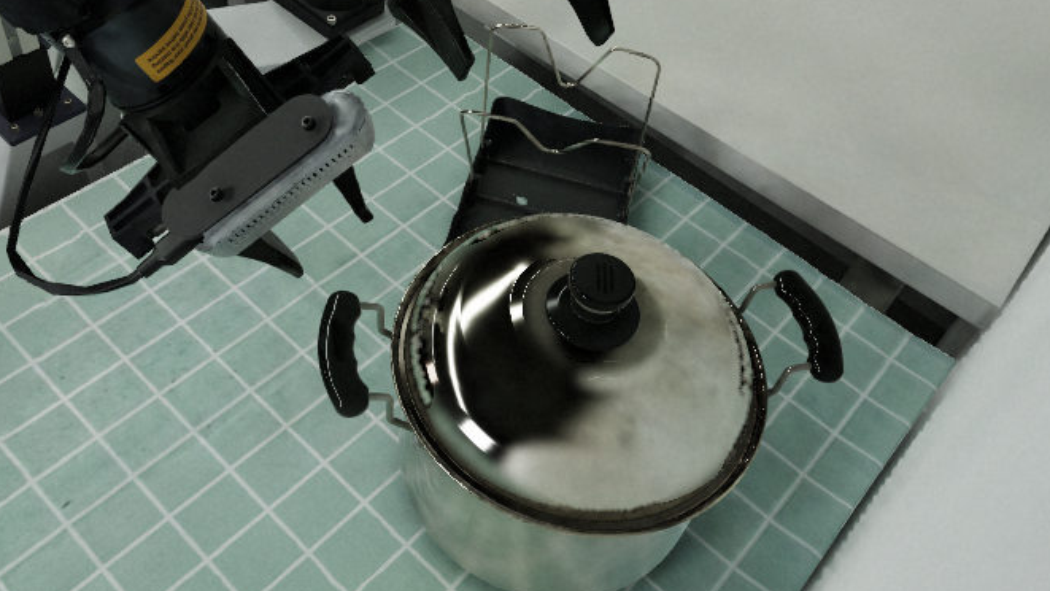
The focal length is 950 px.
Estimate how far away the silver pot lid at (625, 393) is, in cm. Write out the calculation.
True span ≈ 20.6 cm
Endpoints: (416, 289), (743, 453)
Span in pixels = √((743 - 416)² + (453 - 289)²) = 366 px
Distance from the camera = focal length × true span / span in pixels = 950 × 20.6 / 366 = 53.5 cm
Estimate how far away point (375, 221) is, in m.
0.786
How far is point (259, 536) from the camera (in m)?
0.598
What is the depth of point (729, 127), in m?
0.922
